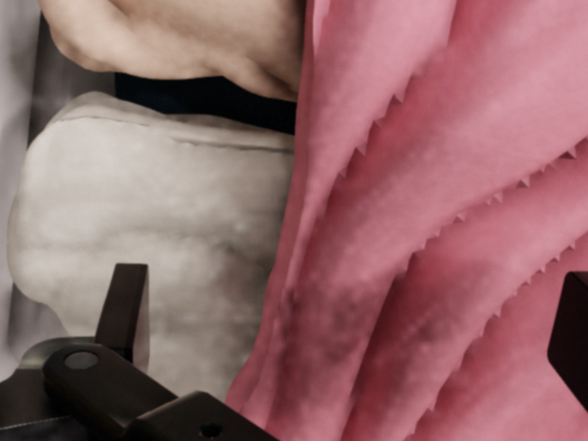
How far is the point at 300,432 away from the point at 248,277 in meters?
0.051

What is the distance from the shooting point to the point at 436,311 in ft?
0.632

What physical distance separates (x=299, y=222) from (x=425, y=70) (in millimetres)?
46

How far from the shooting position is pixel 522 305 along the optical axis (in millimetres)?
208

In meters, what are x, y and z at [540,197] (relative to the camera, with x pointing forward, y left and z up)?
(0.189, -0.058, 0.005)

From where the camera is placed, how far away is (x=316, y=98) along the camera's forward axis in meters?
0.172

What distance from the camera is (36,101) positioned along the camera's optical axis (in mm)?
283

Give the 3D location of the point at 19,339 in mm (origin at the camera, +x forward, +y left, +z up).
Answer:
(316, 119, -51)

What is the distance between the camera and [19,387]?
0.111m

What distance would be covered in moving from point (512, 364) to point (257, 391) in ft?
0.227

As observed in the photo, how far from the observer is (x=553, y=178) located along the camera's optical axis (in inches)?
7.44

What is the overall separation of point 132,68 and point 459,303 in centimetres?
10.5

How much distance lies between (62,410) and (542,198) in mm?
128

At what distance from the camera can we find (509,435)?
0.235 meters

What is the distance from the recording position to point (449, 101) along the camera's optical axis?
0.548 feet

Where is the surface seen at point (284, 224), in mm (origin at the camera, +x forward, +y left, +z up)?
(208, 3, -1)

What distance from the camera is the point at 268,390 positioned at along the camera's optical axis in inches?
8.32
